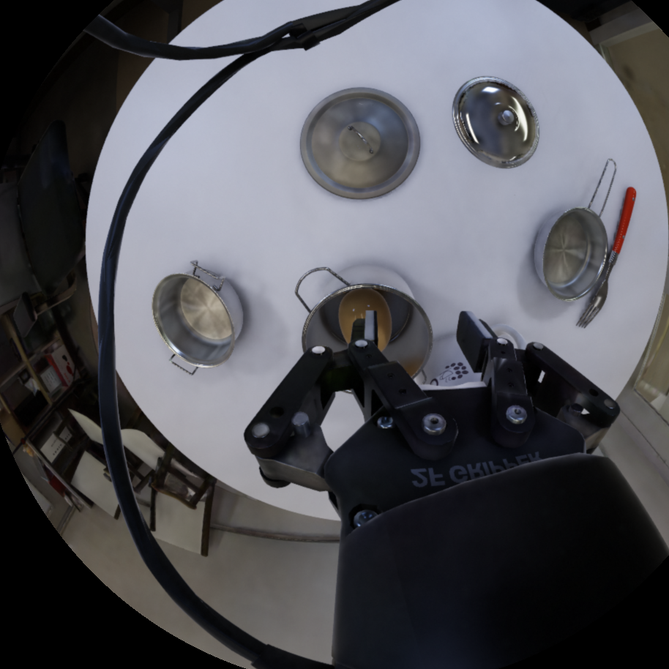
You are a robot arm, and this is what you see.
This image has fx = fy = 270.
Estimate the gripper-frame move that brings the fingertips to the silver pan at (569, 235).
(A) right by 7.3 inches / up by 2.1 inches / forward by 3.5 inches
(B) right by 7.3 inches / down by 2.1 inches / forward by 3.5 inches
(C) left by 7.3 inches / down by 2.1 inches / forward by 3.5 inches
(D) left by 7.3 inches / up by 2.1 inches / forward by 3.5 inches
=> A
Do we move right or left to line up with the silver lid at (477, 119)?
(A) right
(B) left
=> A
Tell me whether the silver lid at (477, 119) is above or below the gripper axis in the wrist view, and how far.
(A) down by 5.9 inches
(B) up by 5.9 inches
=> B
